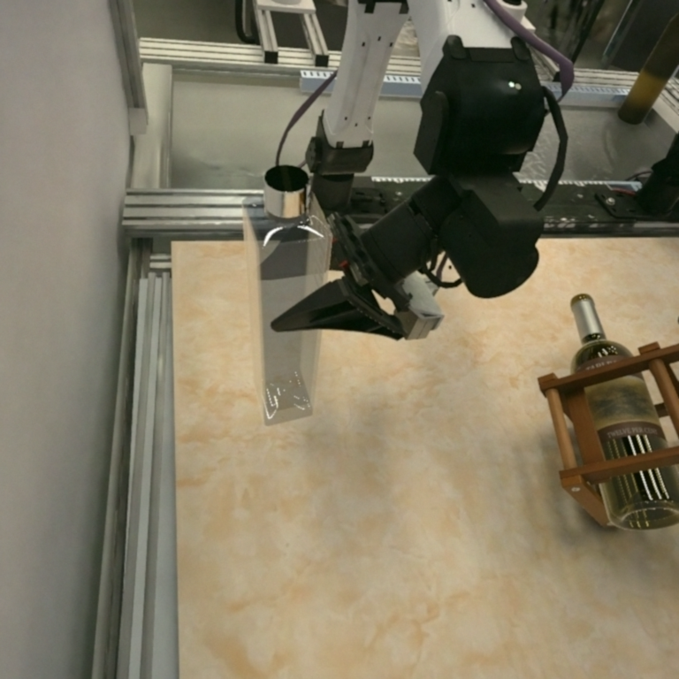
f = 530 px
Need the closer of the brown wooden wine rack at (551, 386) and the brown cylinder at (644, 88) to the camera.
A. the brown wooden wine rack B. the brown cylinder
A.
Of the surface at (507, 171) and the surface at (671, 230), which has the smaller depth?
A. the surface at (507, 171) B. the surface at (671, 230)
A.
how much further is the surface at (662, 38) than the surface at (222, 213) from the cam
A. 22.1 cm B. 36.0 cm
B.
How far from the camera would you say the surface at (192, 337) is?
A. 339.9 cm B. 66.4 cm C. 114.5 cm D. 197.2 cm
B.
